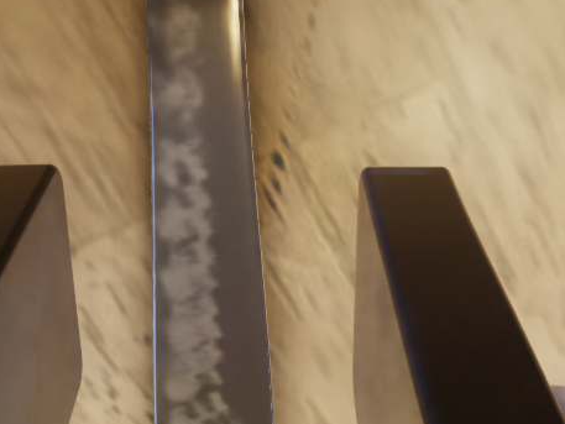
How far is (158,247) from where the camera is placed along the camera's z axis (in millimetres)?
108

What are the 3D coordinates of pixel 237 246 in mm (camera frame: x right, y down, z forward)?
(-5, 4, 108)

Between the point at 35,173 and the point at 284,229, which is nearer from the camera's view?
the point at 35,173

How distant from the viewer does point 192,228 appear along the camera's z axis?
0.11m

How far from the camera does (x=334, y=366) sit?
0.13m

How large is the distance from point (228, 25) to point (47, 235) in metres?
0.04

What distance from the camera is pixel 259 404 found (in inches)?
4.77

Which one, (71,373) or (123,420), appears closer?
(71,373)

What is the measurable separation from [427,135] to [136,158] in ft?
0.12

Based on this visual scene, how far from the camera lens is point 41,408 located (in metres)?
0.07

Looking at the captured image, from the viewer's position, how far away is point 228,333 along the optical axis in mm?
115

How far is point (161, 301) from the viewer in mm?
112

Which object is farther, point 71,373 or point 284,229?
point 284,229

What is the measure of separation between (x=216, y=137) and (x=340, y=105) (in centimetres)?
1.7

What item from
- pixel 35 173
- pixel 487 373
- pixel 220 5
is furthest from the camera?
pixel 220 5

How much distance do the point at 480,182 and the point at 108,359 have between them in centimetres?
5.5

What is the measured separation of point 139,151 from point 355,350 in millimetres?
46

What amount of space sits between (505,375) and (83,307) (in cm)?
8.4

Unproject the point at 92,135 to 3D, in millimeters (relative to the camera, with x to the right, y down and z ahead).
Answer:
(-23, -9, 111)

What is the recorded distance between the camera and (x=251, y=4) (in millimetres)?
104

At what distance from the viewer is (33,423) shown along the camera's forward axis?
2.50 inches

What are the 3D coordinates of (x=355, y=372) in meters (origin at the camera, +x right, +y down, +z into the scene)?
(0.006, 0.013, 0.077)

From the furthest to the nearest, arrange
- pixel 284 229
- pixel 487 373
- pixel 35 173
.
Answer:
pixel 284 229
pixel 35 173
pixel 487 373
